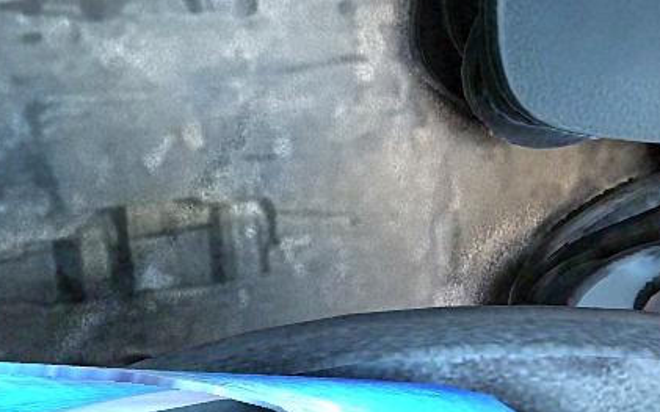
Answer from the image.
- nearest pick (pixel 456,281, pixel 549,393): pixel 549,393
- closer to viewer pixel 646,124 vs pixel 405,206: pixel 646,124
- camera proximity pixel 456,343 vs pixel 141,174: pixel 456,343
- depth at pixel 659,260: 14 inches
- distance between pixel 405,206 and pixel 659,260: 4 inches
